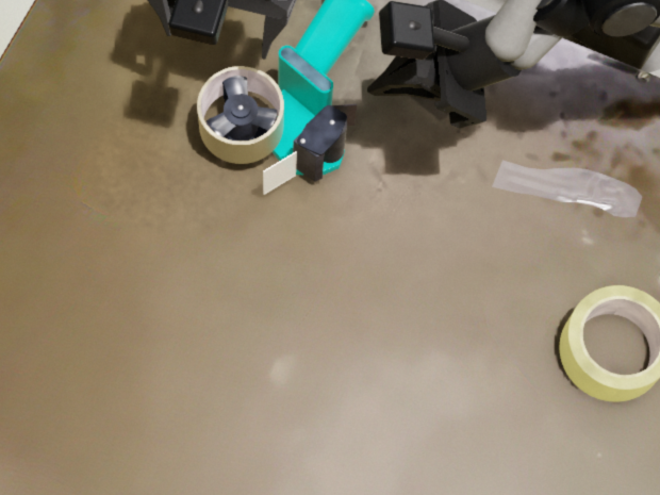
**From where this photo was taken, how far away is the teal tape dispenser at (317, 155)? A rough figure will do. Spell it out.**
one hundred forty-two centimetres

**What's the depth of the beige hollow cylinder at (256, 84) in this frame? A rough figure will do. Spell it out.**
one hundred forty-seven centimetres

**Give the depth of the yellowish tape roll at (638, 308) relative to the camera. A rough figure will do. Spell it out.**
one hundred forty-one centimetres

**What's the z-distance of pixel (578, 347) from the camera? A rough figure will do. Spell it out.**
one hundred thirty-eight centimetres

**Depth reading at the clear tape strip at (616, 201)? A rough figure will do. Spell it out.**
one hundred forty-nine centimetres

